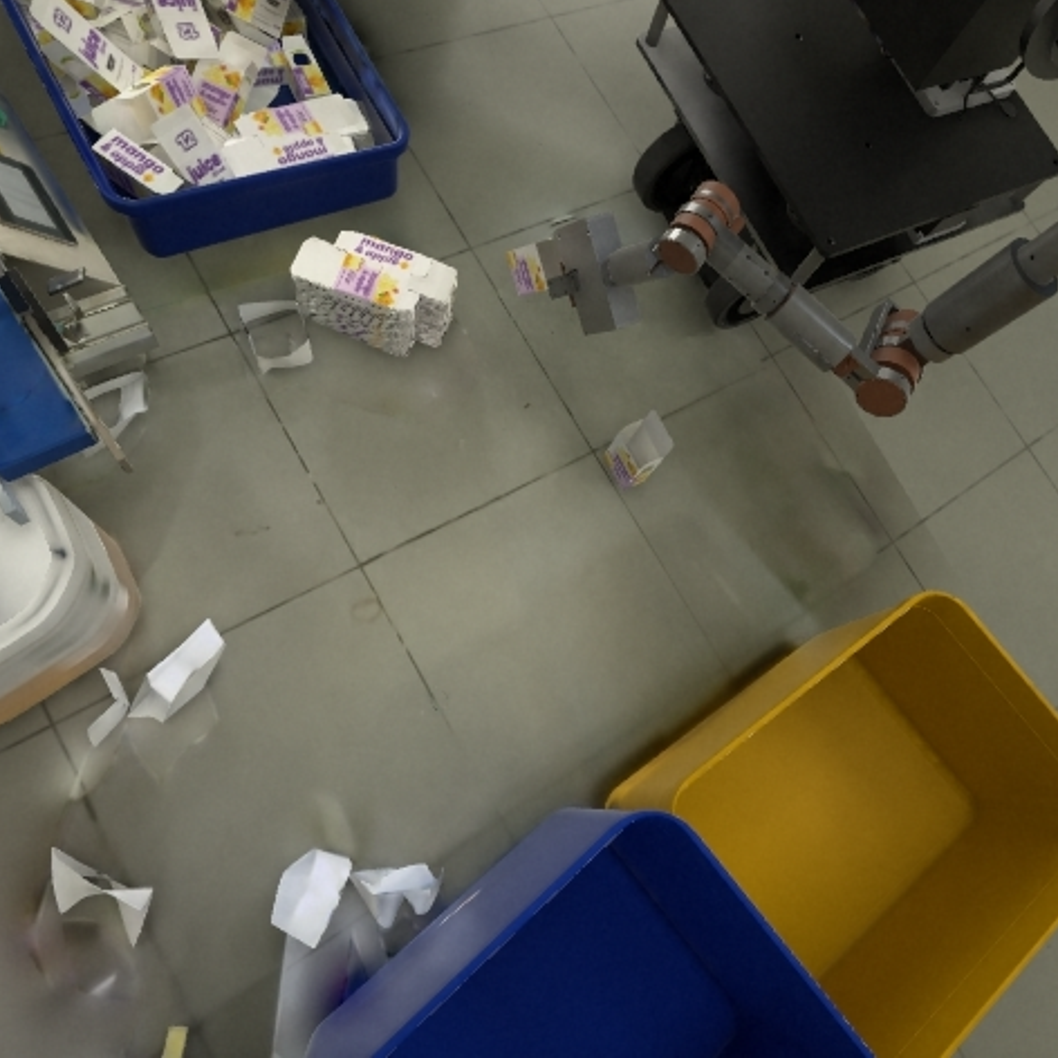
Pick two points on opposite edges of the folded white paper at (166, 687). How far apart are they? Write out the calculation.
Physical size: about 14.5 cm
Edge pixels: (135, 717), (221, 638)
Size in pixels = sqrt((221 - 135)^2 + (717 - 638)^2) = 117 px
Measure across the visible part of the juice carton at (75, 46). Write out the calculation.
Physical size: about 7.5 cm
Edge pixels: (57, 67), (93, 27)
Size in pixels = sqrt((93 - 57)^2 + (67 - 27)^2) = 54 px
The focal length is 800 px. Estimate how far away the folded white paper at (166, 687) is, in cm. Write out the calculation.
Distance = focal length * physical size / size in pixels = 800 * 14.5 / 117 = 99.1 cm
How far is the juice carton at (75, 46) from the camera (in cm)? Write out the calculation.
Distance = focal length * physical size / size in pixels = 800 * 7.5 / 54 = 111.1 cm
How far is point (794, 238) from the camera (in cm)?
115.8
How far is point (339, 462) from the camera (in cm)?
116.0
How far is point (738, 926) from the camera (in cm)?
81.8
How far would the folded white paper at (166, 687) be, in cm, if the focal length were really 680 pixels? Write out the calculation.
Distance = focal length * physical size / size in pixels = 680 * 14.5 / 117 = 84.3 cm
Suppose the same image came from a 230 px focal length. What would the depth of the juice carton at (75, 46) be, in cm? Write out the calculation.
Distance = focal length * physical size / size in pixels = 230 * 7.5 / 54 = 31.9 cm
